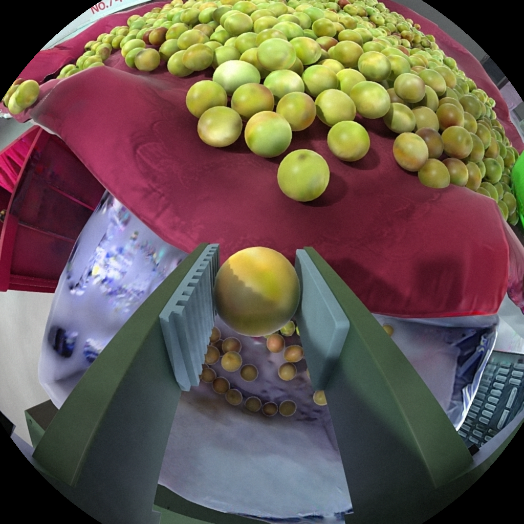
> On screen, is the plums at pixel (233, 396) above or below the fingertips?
In the photo, the plums at pixel (233, 396) is below the fingertips.
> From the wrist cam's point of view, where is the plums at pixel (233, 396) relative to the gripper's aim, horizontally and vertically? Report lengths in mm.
47 mm to the left and 313 mm down, then it's aligned.
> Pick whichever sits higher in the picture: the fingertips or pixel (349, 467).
The fingertips are higher in the picture.
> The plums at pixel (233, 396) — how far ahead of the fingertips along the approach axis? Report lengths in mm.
Something like 141 mm.
